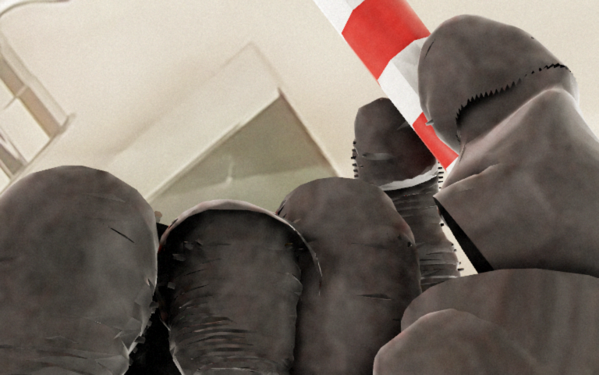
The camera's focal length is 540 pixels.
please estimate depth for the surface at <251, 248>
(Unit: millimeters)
66 millimeters
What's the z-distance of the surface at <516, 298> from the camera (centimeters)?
4.7 centimeters
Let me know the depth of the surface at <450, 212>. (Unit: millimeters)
61 millimeters
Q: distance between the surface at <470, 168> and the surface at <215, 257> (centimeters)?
3.5 centimeters
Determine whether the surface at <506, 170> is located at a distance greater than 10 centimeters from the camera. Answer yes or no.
no
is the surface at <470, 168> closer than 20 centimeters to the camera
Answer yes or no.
yes
